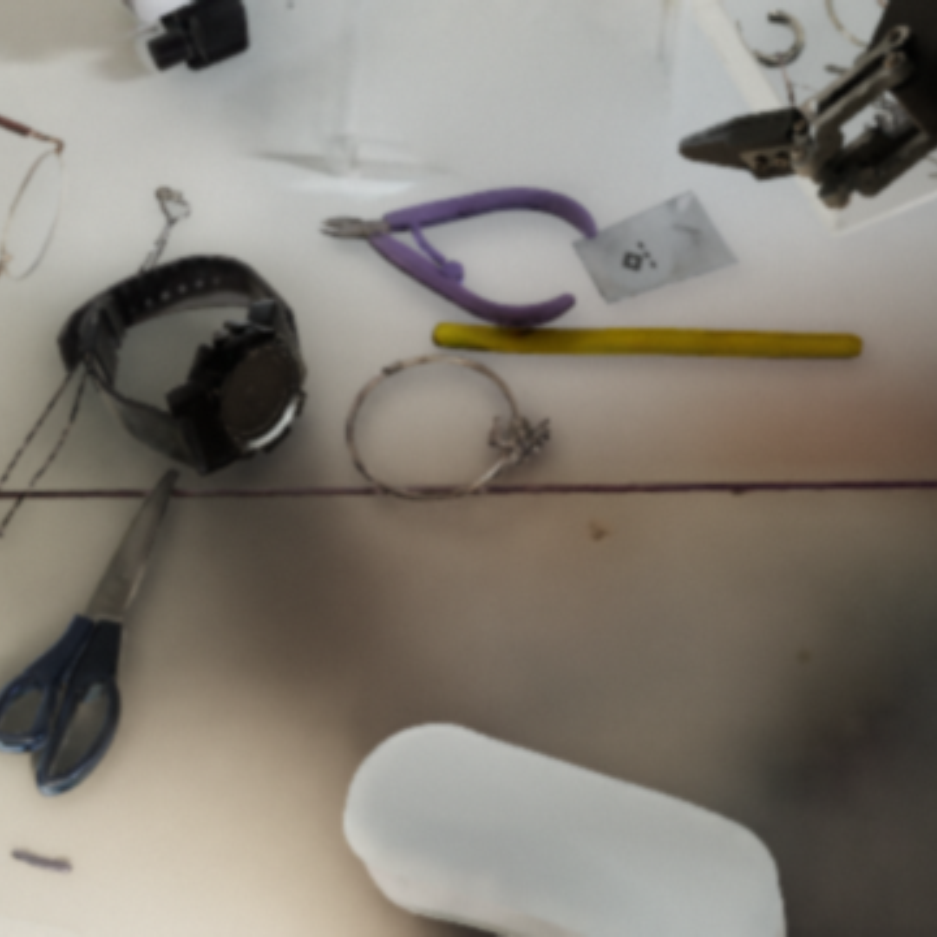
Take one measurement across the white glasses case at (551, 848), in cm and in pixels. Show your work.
Real size ~ 15.9 cm
Edge pixels: (348, 797), (783, 906)
Size in the image = sqrt((783 - 348)**2 + (906 - 797)**2) = 448 px
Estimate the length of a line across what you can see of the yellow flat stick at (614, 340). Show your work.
Real size ~ 16.2 cm
Edge pixels: (432, 337), (861, 346)
Size in the image = sqrt((861 - 432)**2 + (346 - 337)**2) = 429 px
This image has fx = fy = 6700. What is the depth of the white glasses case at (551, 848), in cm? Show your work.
Depth = focal length * real size / size in the image = 6700 * 15.9 / 448 = 237.8 cm
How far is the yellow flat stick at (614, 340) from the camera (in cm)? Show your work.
Depth = focal length * real size / size in the image = 6700 * 16.2 / 429 = 253.0 cm
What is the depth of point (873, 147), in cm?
233.0
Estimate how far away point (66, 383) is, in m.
2.53
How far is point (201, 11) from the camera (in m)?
2.59
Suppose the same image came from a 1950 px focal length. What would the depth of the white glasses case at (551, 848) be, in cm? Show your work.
Depth = focal length * real size / size in the image = 1950 * 15.9 / 448 = 69.2 cm
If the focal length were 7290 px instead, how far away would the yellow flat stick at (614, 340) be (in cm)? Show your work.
Depth = focal length * real size / size in the image = 7290 * 16.2 / 429 = 275.3 cm
